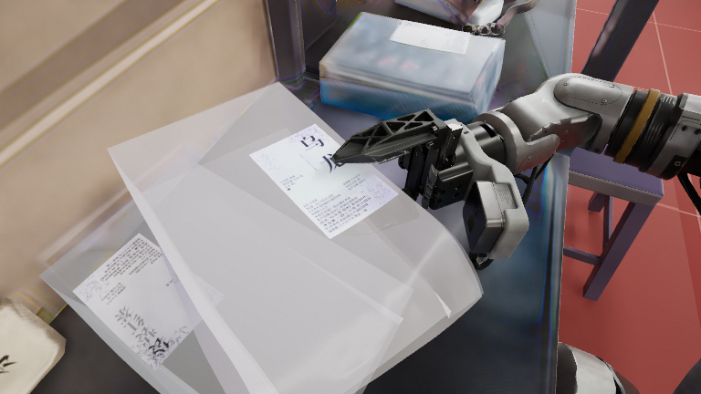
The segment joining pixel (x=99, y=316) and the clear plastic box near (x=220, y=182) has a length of 0.123 meters.
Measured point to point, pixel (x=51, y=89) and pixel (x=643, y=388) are 1.372 meters apart.
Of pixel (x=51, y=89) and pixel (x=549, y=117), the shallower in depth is pixel (x=51, y=89).
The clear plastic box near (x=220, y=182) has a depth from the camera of 0.272 meters.
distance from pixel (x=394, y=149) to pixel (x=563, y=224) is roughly 0.246 meters
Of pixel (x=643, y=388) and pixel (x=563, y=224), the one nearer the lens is pixel (x=563, y=224).
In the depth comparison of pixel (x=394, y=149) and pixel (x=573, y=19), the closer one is pixel (x=394, y=149).
